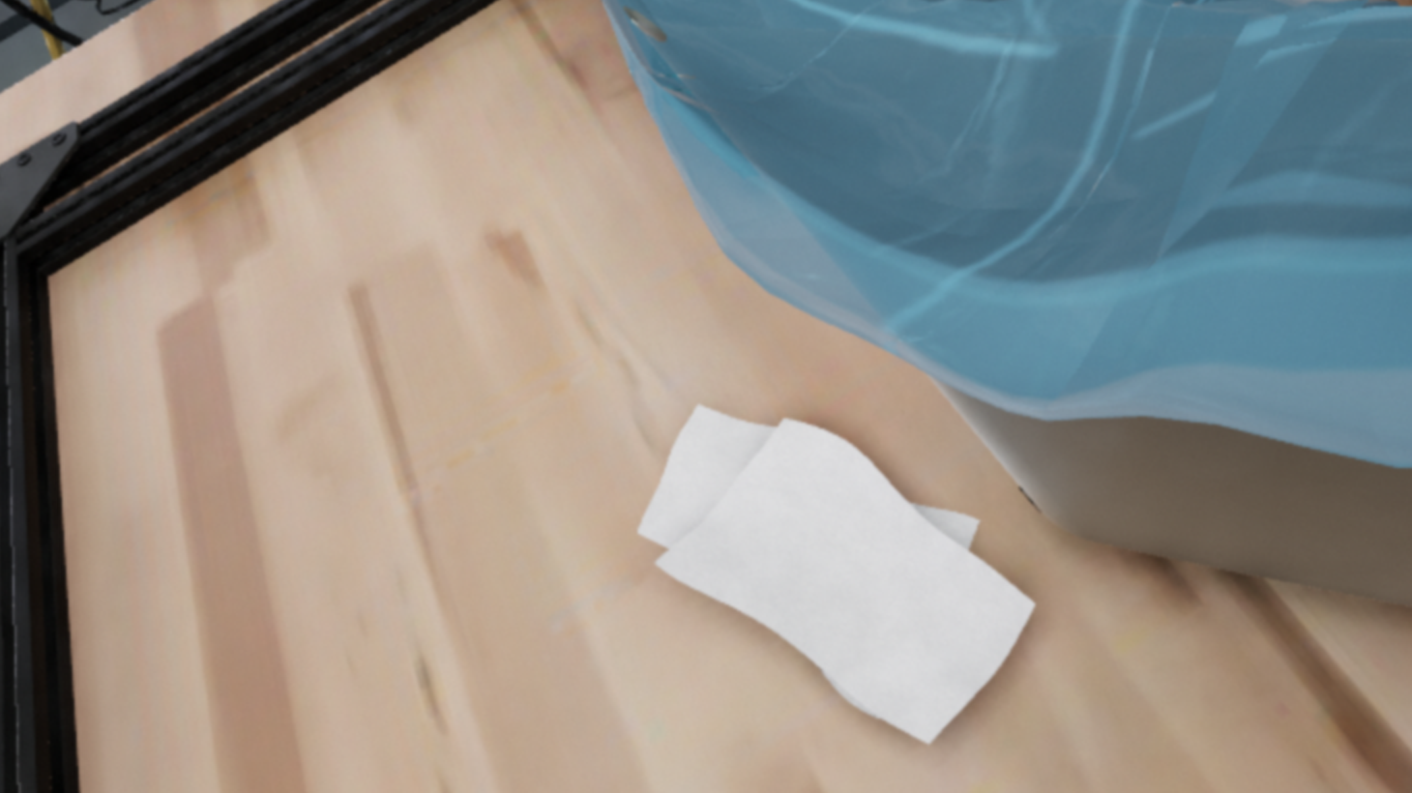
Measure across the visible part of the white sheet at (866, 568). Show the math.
True span ≈ 5.4 cm
Edge pixels: (797, 649), (916, 511)
Span in pixels = √((916 - 797)² + (649 - 511)²) = 182 px
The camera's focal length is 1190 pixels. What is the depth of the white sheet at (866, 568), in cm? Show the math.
Depth = focal length · true span / span in pixels = 1190 · 5.4 / 182 = 35.3 cm
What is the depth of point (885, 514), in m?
0.361
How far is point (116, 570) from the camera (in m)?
0.459
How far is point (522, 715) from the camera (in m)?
0.370
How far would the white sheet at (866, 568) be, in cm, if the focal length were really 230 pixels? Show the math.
Depth = focal length · true span / span in pixels = 230 · 5.4 / 182 = 6.8 cm
